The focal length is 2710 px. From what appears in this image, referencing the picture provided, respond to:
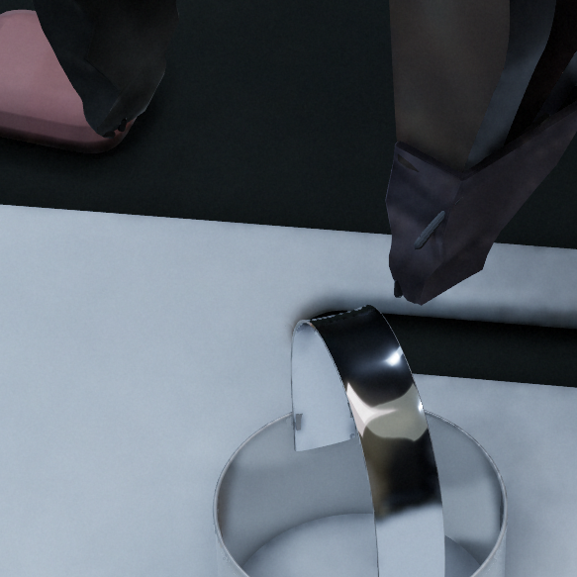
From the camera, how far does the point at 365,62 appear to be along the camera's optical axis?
2.203ft

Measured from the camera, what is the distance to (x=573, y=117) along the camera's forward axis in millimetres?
365

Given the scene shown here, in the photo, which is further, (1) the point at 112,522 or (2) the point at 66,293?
(2) the point at 66,293

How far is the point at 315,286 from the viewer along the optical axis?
0.600 metres

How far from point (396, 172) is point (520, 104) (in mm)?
19

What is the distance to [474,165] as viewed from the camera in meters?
0.354

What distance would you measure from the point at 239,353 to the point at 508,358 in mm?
60

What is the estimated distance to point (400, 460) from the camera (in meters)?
0.474

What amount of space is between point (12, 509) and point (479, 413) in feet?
0.328

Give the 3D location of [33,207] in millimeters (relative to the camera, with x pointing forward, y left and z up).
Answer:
(623, 59, 19)

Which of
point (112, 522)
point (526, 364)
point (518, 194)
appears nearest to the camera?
point (518, 194)

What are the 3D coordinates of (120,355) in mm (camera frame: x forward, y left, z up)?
(586, 36, -15)

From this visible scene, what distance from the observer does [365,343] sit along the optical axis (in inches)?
18.95

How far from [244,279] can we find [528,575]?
0.343 feet

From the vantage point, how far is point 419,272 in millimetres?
377

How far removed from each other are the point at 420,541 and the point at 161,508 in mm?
88

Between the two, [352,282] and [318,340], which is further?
[352,282]

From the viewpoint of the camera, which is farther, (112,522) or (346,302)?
(346,302)

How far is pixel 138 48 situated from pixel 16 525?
170 millimetres

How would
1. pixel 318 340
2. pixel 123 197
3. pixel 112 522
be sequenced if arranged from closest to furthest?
pixel 318 340 < pixel 112 522 < pixel 123 197

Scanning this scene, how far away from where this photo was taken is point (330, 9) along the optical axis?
27.07 inches

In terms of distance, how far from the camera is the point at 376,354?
479 mm

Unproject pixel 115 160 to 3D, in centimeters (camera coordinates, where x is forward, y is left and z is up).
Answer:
(64.7, 4.1, 3.1)
